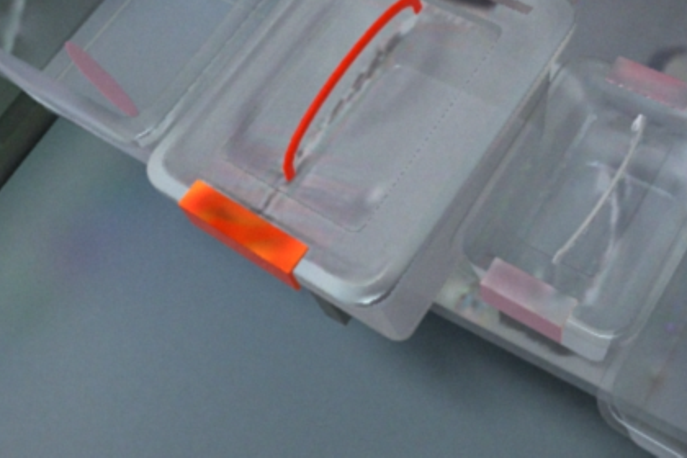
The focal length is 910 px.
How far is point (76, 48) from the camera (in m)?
0.465
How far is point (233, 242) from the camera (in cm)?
40.1
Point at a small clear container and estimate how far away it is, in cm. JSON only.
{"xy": [542, 298], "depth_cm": 38.7}
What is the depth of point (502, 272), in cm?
39.6
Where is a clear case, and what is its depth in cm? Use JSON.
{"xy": [386, 157], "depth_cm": 41.3}
